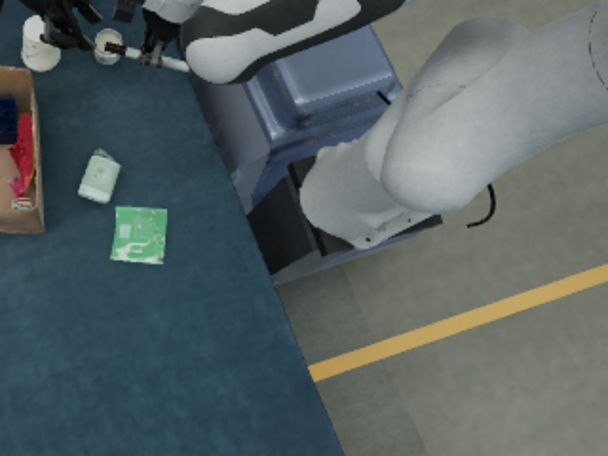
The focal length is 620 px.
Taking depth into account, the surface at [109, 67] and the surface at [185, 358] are fifty-four centimetres apart.
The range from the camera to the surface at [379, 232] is one hundred sixteen centimetres.
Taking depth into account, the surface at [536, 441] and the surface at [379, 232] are one hundred thirteen centimetres apart.
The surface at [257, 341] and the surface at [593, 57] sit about sixty centimetres from each other.
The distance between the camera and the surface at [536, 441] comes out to two hundred three centimetres.
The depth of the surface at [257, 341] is one hundred seven centimetres.
